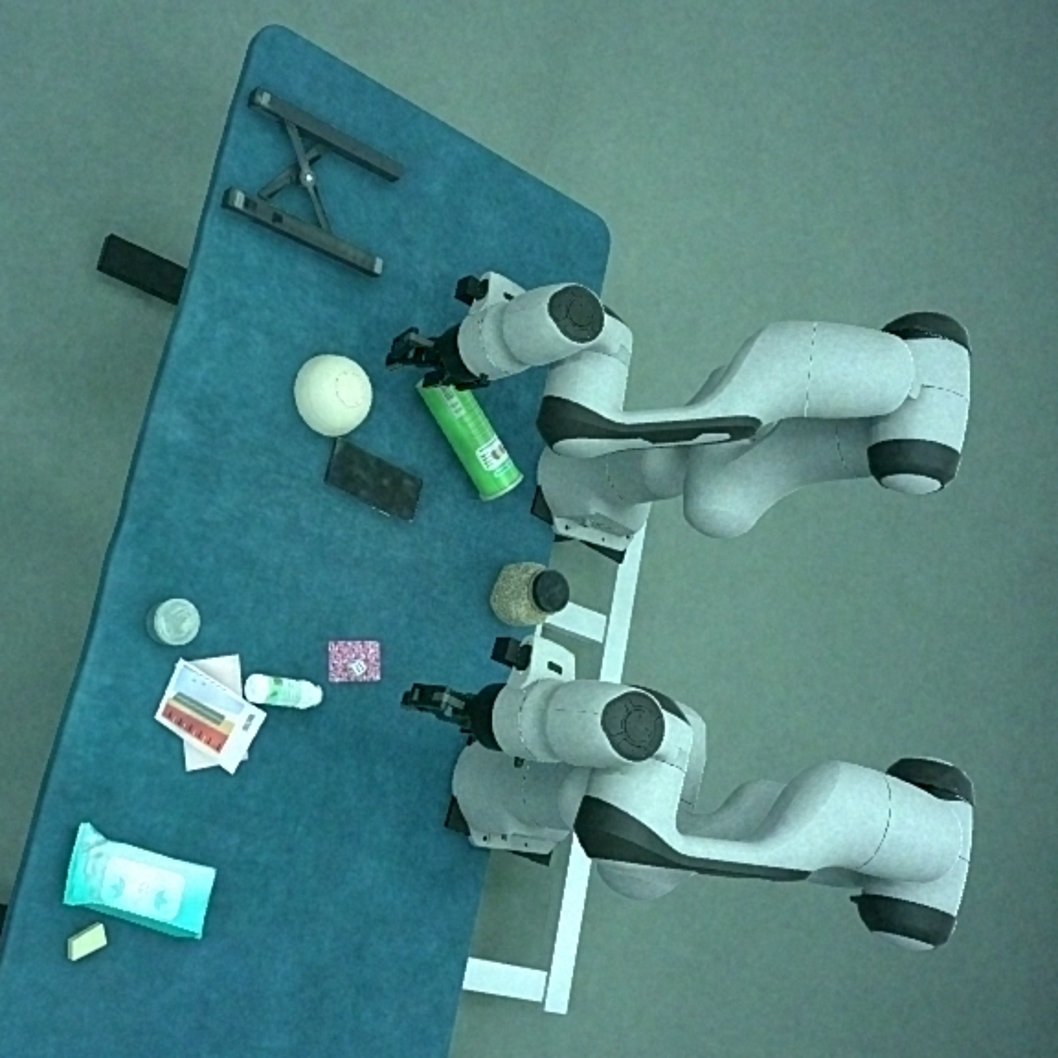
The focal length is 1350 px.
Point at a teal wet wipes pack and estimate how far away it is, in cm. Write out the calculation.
Location: (107, 871)
Opposite edges: (69, 861), (207, 901)
Size in pixels = √((207 - 69)² + (901 - 861)²) = 144 px
Real size ≈ 18.4 cm
Distance = focal length × real size / size in pixels = 1350 × 18.4 / 144 = 172.5 cm
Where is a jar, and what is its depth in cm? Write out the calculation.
Location: (515, 603)
Opposite edges: (516, 564), (523, 626)
Size in pixels = √((523 - 516)² + (626 - 564)²) = 62 px
Real size ≈ 9.3 cm
Distance = focal length × real size / size in pixels = 1350 × 9.3 / 62 = 202.5 cm
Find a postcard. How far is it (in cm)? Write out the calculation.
Location: (195, 717)
Opposite edges: (189, 742), (225, 687)
Size in pixels = √((225 - 189)² + (742 - 687)²) = 66 px
Real size ≈ 8.6 cm
Distance = focal length × real size / size in pixels = 1350 × 8.6 / 66 = 175.9 cm
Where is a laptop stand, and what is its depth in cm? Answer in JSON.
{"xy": [302, 173], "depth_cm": 190.7}
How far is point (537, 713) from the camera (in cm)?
139.0
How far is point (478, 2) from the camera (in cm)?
311.9
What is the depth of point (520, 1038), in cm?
289.6
